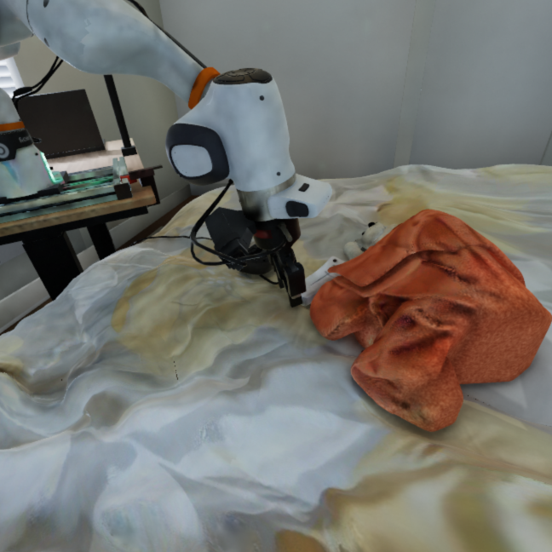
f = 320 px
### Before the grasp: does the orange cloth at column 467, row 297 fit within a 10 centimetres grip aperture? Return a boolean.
False

